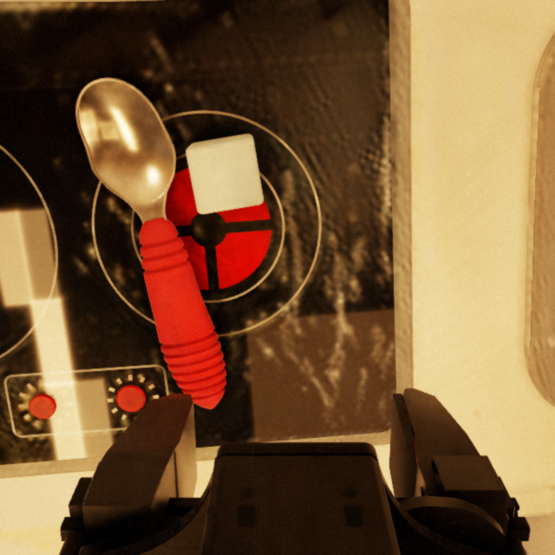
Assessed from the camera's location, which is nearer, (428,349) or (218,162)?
(218,162)

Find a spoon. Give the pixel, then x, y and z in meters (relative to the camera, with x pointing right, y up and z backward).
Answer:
(116, 154), at (-0.061, 0.047, -0.254)

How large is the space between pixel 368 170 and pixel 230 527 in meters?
0.188

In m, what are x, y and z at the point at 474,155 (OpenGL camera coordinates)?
(0.079, 0.049, -0.267)

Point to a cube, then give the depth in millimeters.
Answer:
(218, 159), 233 millimeters

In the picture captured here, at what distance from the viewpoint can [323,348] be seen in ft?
0.922

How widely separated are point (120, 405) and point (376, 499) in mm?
198

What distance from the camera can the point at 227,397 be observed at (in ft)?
0.935

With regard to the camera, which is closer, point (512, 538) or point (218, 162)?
point (512, 538)

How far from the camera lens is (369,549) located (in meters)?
0.093

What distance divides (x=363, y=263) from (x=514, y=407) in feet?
0.325

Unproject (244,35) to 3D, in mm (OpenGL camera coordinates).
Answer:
(-12, 90, -246)

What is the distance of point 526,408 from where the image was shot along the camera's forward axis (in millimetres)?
298

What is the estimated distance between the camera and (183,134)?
0.255m

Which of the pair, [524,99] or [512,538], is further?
[524,99]

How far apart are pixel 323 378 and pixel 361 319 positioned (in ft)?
0.100

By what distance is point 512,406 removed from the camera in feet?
0.977

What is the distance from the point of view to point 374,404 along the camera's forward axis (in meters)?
0.289

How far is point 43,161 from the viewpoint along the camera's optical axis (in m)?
0.255
